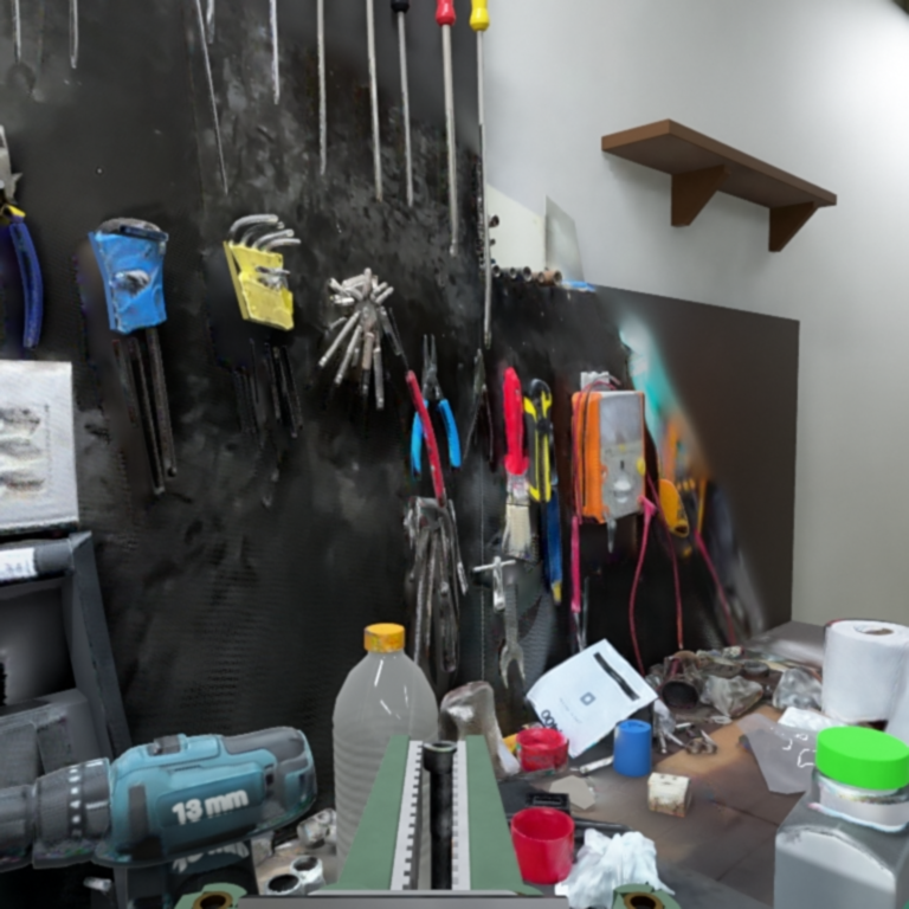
<question>Tool tip moves 45 centimetres along its heading. Still short of the green bottle cap at x=868, y=768 afterwards? Return a boolean.</question>
<answer>False</answer>
<question>The green bottle cap at x=868, y=768 is to the right of the end effector, true? Return a boolean.</question>
<answer>True</answer>
